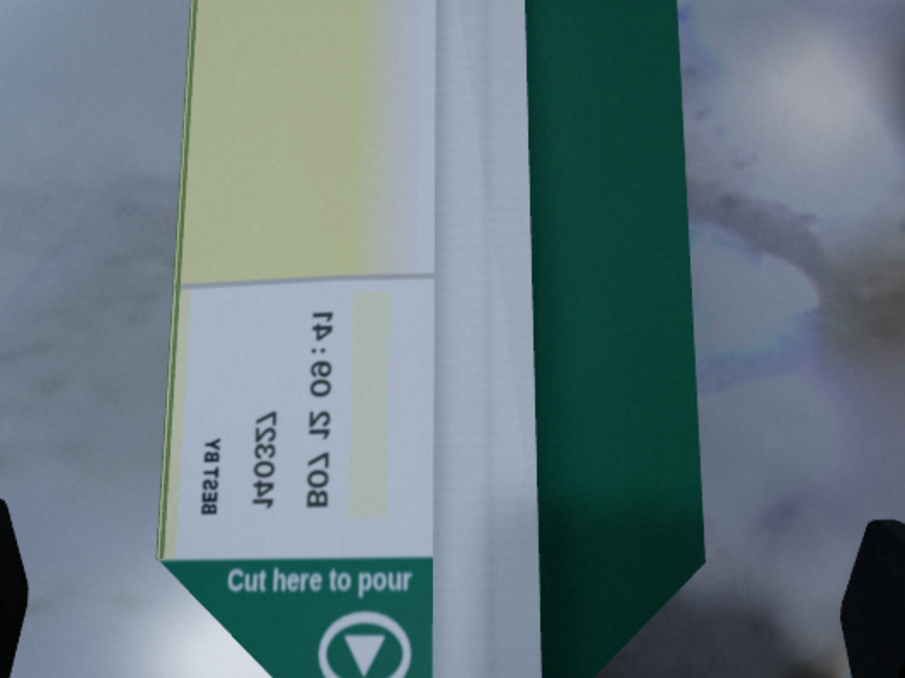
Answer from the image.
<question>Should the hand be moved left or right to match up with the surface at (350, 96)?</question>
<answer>Easy: left.</answer>
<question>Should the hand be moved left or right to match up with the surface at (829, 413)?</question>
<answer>Easy: right.</answer>
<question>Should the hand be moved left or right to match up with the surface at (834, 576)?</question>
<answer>Easy: right.</answer>
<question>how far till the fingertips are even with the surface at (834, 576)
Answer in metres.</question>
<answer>Looks like 0.123 metres.</answer>
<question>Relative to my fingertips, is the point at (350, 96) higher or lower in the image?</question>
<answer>The point at (350, 96) is higher in the image.</answer>
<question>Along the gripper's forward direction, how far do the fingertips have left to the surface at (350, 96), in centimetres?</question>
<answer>4.5 centimetres.</answer>
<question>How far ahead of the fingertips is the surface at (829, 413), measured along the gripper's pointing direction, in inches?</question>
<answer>About 6.1 inches, forward only.</answer>
